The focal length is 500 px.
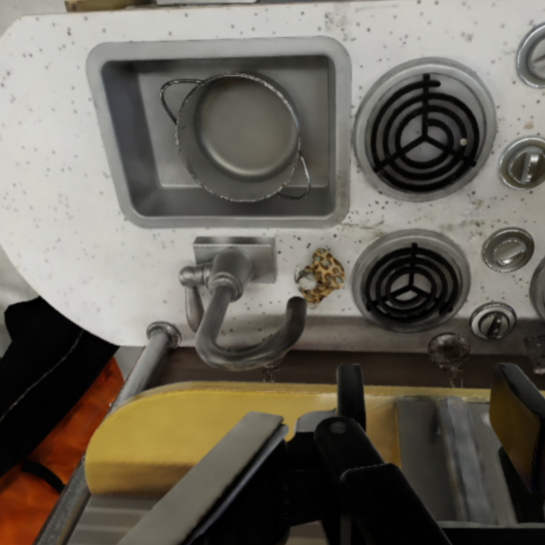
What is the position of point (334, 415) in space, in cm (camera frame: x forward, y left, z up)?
(13.3, -1.7, -3.9)

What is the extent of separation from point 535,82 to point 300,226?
0.853 ft

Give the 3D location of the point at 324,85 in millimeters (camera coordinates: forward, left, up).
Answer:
(545, -58, 195)

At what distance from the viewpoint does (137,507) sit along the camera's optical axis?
43.1 cm

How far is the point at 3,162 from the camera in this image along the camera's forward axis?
57.2 cm

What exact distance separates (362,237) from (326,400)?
24.6 centimetres

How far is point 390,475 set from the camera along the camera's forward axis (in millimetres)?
92

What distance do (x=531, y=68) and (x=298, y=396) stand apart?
0.35 meters

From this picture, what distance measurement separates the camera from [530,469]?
12.3cm

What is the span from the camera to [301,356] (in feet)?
2.07

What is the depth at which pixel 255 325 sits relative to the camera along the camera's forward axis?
0.63m

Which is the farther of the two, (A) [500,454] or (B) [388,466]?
(A) [500,454]

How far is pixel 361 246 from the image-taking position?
0.56 meters

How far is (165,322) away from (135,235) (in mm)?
121

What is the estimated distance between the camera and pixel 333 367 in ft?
1.99
